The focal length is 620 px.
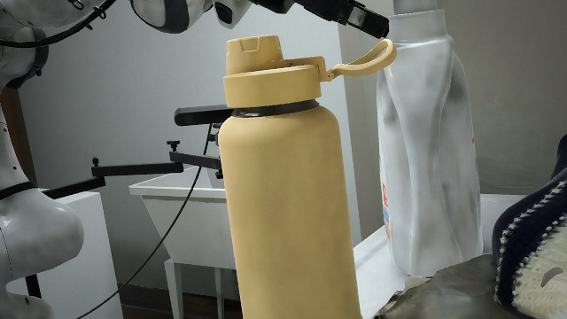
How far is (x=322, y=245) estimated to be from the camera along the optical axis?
1.415 feet

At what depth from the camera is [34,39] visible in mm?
1002

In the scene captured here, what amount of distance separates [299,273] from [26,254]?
67.4 cm

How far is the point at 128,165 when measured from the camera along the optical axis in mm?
1479

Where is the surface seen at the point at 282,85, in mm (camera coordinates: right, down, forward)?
(-1, -50, 419)

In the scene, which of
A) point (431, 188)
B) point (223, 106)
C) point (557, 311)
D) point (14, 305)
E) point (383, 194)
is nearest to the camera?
point (557, 311)

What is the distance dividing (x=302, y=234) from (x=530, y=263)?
164 millimetres

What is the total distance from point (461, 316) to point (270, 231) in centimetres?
18.2

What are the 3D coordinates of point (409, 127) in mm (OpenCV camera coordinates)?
(122, -31, 596)

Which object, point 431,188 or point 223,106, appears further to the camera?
point 223,106

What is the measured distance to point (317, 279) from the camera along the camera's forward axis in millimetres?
432

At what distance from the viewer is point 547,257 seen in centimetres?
43.4

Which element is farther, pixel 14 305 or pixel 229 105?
pixel 14 305

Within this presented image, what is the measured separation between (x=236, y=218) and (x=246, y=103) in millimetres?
83

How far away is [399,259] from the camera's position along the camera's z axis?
65.3 centimetres

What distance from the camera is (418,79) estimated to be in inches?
23.66

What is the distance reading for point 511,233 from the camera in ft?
1.55
